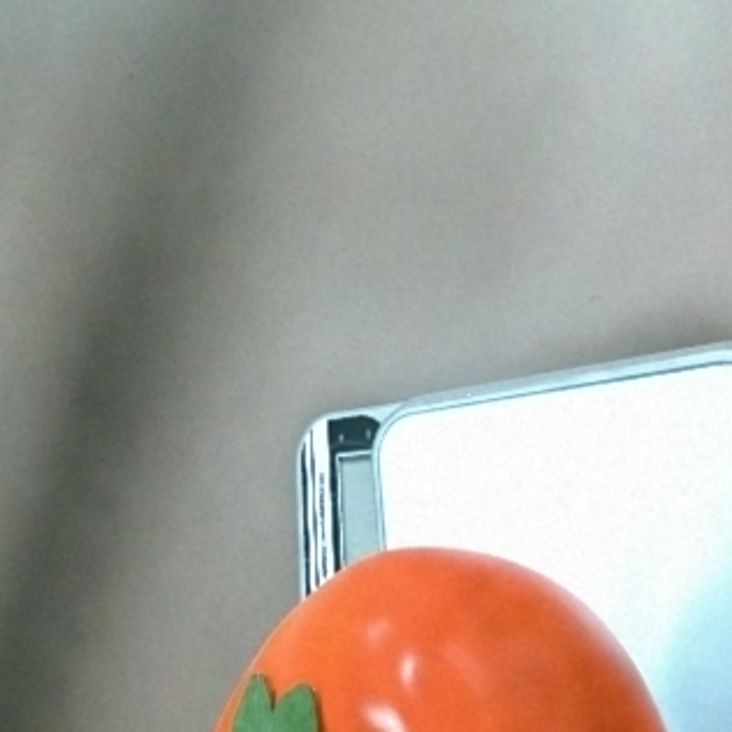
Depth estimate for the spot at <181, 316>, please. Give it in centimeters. 40.8 cm
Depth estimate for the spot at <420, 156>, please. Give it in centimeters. 32.5 cm
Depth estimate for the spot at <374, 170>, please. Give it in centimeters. 34.0 cm
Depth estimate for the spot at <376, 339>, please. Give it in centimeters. 33.1 cm
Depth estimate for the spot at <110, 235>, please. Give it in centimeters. 45.1 cm
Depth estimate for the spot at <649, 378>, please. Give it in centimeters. 21.9 cm
